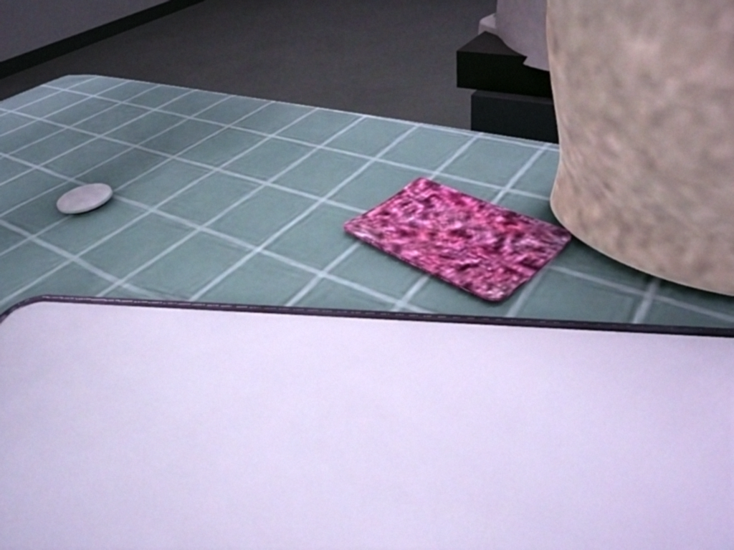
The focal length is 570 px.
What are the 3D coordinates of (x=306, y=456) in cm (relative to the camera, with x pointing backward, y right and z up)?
(-16.1, -1.7, -5.2)

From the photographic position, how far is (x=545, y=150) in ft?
0.996

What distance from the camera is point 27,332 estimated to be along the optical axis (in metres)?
0.219

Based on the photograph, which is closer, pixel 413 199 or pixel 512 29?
pixel 413 199

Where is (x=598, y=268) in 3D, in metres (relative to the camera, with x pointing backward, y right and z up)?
(-0.223, 0.090, 0.002)

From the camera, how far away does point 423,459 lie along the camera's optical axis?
0.157 metres

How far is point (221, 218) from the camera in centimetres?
28.5

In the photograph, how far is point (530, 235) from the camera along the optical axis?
0.239 m

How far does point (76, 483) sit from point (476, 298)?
14.5cm

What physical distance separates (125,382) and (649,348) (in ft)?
0.563

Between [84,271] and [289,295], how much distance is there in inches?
4.03

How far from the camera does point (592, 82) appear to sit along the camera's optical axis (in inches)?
6.98

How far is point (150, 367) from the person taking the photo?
0.645ft

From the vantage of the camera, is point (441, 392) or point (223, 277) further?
point (223, 277)

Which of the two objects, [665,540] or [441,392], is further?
[441,392]

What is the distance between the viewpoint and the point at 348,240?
0.257m

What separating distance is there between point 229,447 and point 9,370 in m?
0.096
